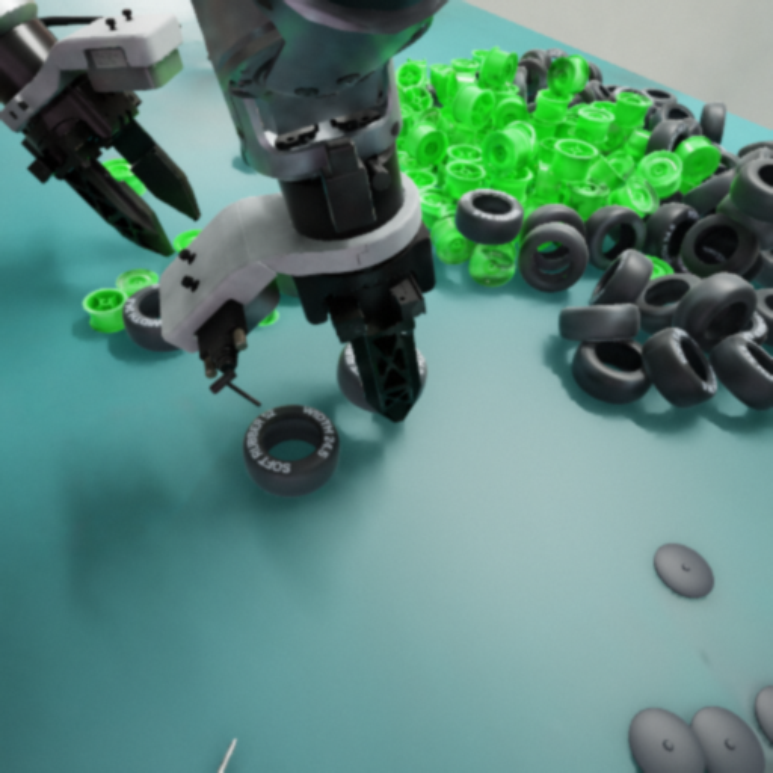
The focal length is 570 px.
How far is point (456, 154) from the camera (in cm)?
50.9
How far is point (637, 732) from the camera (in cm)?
22.7
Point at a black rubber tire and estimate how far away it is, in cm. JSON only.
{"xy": [289, 429], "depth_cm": 31.9}
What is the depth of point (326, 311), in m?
0.26
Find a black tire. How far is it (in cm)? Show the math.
Location: (595, 320)
Edge pixels: (598, 305), (600, 341)
Apparent span = √((600 − 598)² + (341 − 305)²) = 36 px
Real span ≈ 2.2 cm
Distance = focal length × real span ÷ apparent span = 570 × 2.2 ÷ 36 = 34.8 cm
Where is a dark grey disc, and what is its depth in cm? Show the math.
Location: (736, 751)
Edge pixels: (699, 739), (759, 739)
Apparent span = 759 − 699 = 60 px
Real span ≈ 2.5 cm
Distance = focal length × real span ÷ apparent span = 570 × 2.5 ÷ 60 = 23.8 cm
